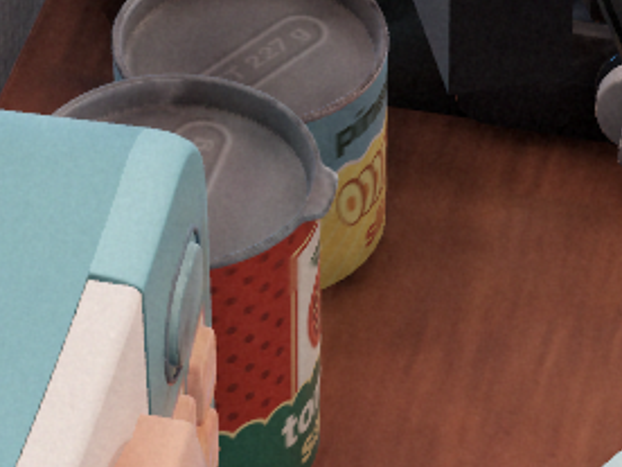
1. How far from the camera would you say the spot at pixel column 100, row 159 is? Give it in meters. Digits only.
0.836
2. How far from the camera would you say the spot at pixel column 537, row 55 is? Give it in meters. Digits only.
0.849
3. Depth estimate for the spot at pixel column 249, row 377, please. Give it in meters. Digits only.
0.945
